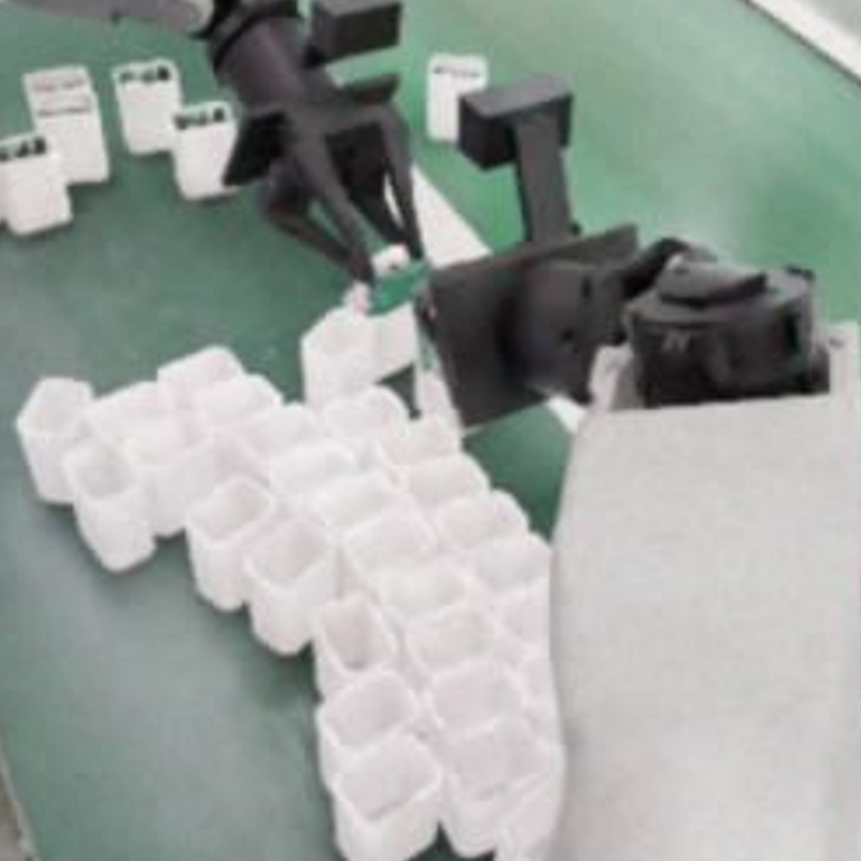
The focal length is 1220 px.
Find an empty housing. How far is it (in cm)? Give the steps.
Pixel: (404, 810)
Edge pixels: (336, 840), (440, 770)
Size in the image = sqrt((440 - 336)^2 + (840 - 770)^2) = 125 px
True size ≈ 5.6 cm
Depth = focal length * true size / size in the image = 1220 * 5.6 / 125 = 54.7 cm
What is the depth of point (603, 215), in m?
0.882
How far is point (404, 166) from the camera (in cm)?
69.5
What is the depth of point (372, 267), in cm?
68.0
